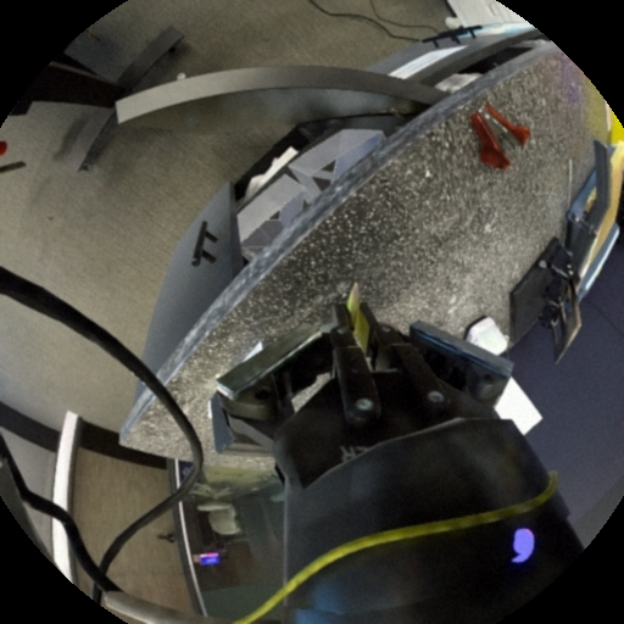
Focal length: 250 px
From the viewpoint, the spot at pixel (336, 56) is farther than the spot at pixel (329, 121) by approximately 6 in.
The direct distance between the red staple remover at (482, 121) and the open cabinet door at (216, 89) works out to 8 in.
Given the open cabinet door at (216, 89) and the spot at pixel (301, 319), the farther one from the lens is the spot at pixel (301, 319).
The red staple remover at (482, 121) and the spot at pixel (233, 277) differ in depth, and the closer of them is the red staple remover at (482, 121).
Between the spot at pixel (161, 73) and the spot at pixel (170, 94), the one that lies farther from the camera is the spot at pixel (161, 73).
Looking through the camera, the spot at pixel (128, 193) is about 28 in away.
